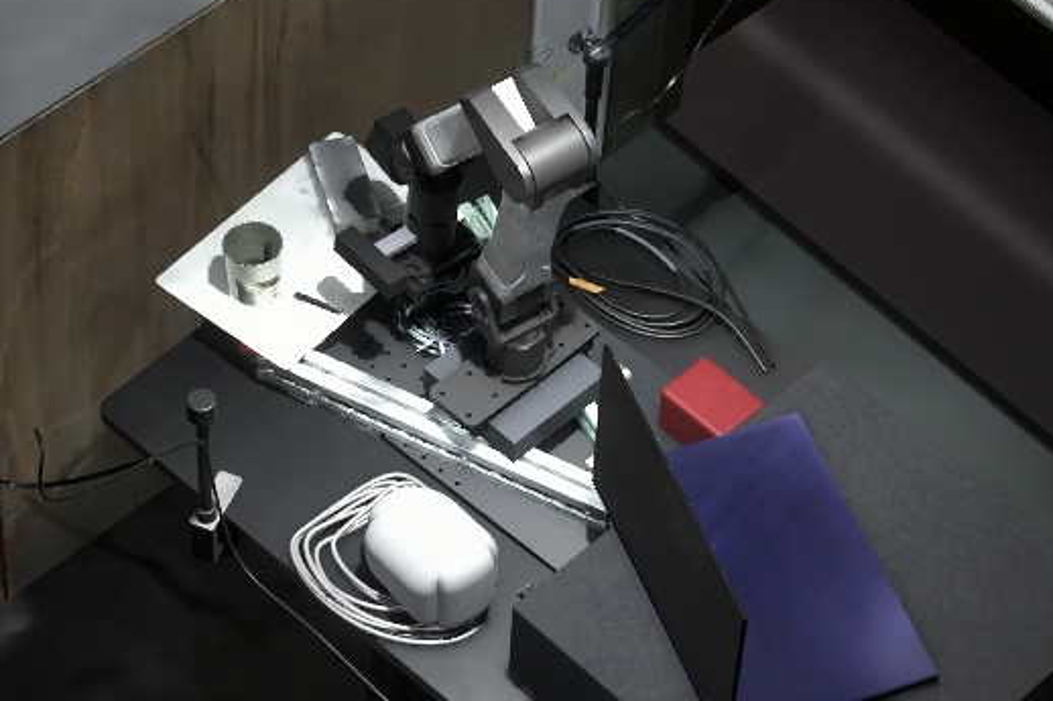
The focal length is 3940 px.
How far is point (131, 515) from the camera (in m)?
5.321
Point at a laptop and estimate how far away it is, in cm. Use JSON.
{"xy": [767, 508], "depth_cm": 412.9}
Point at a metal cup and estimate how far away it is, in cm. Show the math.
Pixel: (253, 255)
Opposite edges: (252, 221), (252, 306)
Size in the image = 306 - 221 = 85 px
True size: about 9.3 cm
Depth = focal length * true size / size in the image = 3940 * 9.3 / 85 = 431.1 cm
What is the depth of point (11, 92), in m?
4.496
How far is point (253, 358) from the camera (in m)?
4.370
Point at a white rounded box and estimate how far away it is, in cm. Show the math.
Pixel: (434, 533)
Opposite edges: (377, 502), (485, 610)
Size in the image = sqrt((485 - 377)^2 + (610 - 502)^2) = 153 px
True size: about 16.3 cm
Depth = focal length * true size / size in the image = 3940 * 16.3 / 153 = 419.8 cm
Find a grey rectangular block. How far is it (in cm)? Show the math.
Pixel: (340, 192)
Opposite edges: (321, 195), (369, 178)
Size in the image = sqrt((369 - 321)^2 + (195 - 178)^2) = 51 px
True size: about 5.8 cm
Depth = focal length * true size / size in the image = 3940 * 5.8 / 51 = 448.1 cm
